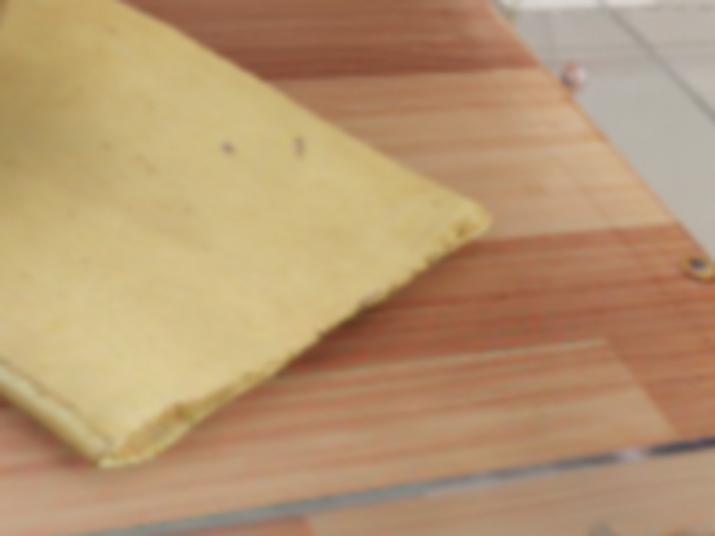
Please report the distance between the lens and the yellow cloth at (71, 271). Maybe 27.9 centimeters.
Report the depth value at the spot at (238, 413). It's 27.2 centimeters away.
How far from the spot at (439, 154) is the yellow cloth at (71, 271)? It comes to 9.6 centimeters.
